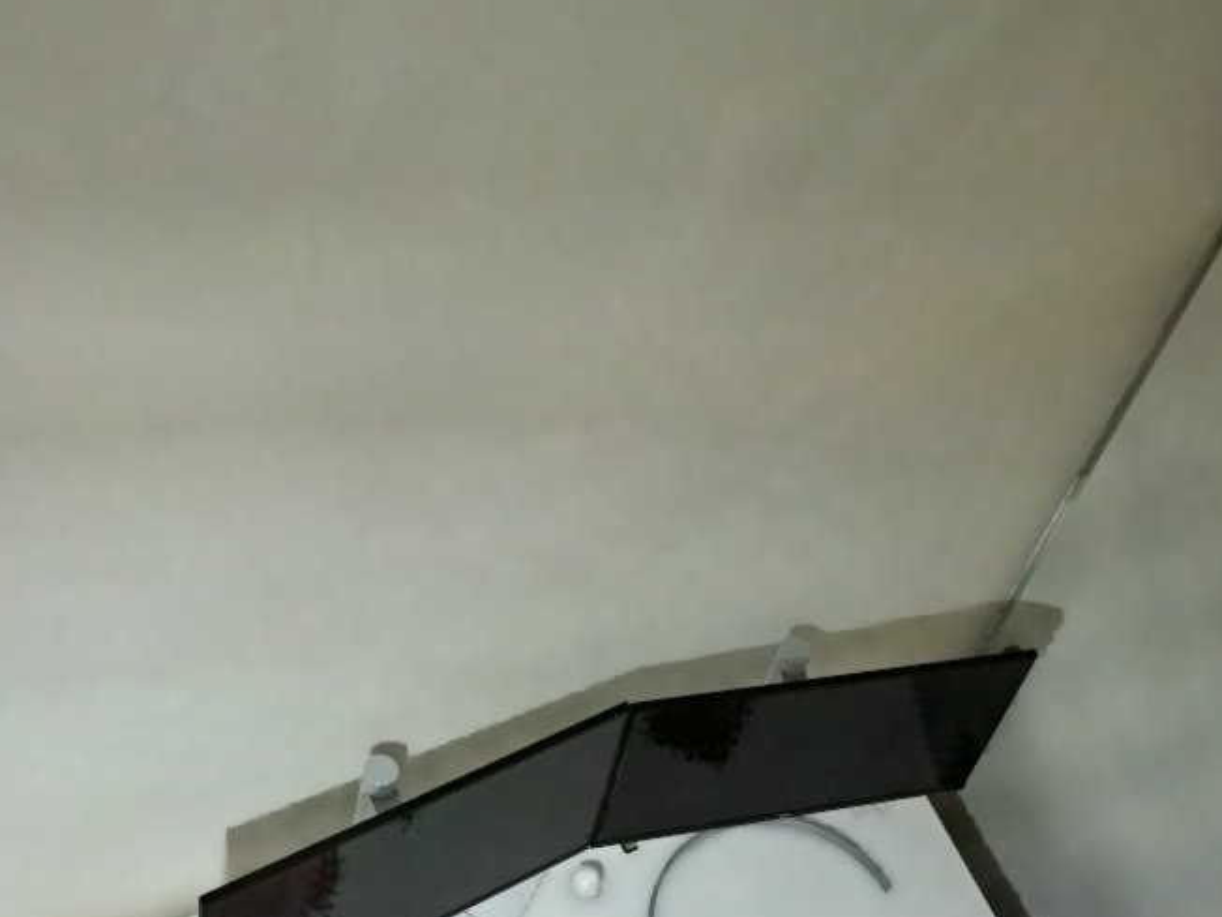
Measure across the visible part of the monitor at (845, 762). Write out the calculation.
Physical span ≈ 61.1 cm
Opposite edges: (601, 803), (989, 739)
Span in pixels = √((989 - 601)² + (803 - 739)²) = 393 px
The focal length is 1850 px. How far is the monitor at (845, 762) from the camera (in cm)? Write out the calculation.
Depth = focal length × physical span / span in pixels = 1850 × 61.1 / 393 = 287.6 cm
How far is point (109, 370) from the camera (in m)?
1.77
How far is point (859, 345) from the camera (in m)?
2.31
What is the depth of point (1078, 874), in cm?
309.7
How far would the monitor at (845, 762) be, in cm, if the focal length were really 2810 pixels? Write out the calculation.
Depth = focal length × physical span / span in pixels = 2810 × 61.1 / 393 = 436.9 cm
